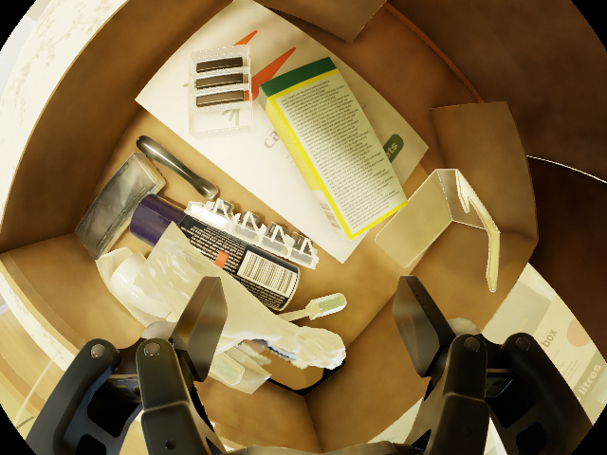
What distance is the surface at (262,172) from the camera at? Reply in plain English.
Answer:
The distance between the lens and the surface at (262,172) is 147 millimetres.
Give me the depth of the translucent plastic bag @ (180,278). Reply in plain English.
Answer:
Relative to the camera, the translucent plastic bag @ (180,278) sits at a depth of 112 millimetres.
The clear plastic case @ (220,68) nearer to the lens than the grey rectangular case @ (130,193)?
Answer:
Yes.
